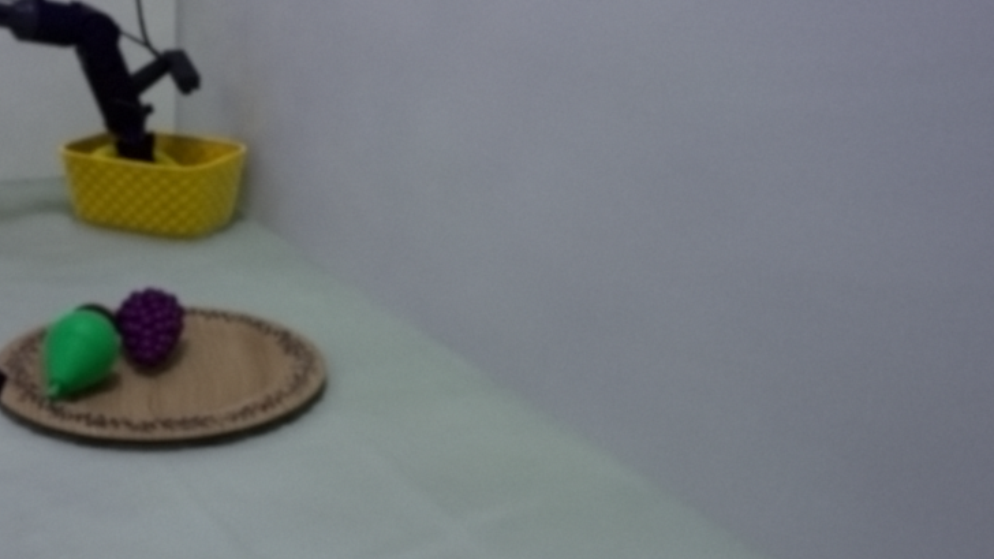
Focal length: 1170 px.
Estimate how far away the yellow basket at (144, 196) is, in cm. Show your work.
True size: about 22.6 cm
Opposite edges: (65, 171), (236, 195)
Apparent size = sqrt((236 - 65)^2 + (195 - 171)^2) = 173 px
Distance from the camera = focal length * true size / apparent size = 1170 * 22.6 / 173 = 152.8 cm
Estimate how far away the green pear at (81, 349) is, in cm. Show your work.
True size: about 6.9 cm
Opposite edges: (81, 310), (81, 386)
Apparent size = 386 - 310 = 76 px
Distance from the camera = focal length * true size / apparent size = 1170 * 6.9 / 76 = 106.2 cm
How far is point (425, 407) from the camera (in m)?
1.08
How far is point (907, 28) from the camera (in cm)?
72.4
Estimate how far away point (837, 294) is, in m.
0.79
